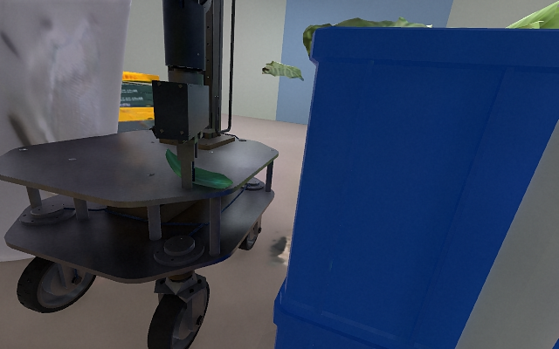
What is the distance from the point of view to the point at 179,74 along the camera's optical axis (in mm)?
348

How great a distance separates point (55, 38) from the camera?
1.882 ft

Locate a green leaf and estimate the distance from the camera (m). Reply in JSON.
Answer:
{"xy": [210, 180], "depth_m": 0.454}

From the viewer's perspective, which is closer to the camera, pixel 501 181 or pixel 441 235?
pixel 501 181

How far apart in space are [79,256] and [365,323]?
49.1cm

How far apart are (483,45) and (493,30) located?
0.010 m

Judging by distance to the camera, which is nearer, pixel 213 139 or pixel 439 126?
pixel 439 126

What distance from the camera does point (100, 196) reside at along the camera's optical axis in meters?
0.364

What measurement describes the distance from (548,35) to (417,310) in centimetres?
25.6

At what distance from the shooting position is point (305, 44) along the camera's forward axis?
35.0cm

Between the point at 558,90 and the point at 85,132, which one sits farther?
the point at 85,132

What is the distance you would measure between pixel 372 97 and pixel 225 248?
0.414 meters

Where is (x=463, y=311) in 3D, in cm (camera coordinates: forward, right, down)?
(23.7, 18.1, 13.4)

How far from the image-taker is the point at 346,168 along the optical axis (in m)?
0.238

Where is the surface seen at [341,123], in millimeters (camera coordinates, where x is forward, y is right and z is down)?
(229, 59, -49)

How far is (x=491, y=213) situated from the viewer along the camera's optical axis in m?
0.208

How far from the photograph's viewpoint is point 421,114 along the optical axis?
0.677ft

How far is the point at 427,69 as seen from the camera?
0.646ft
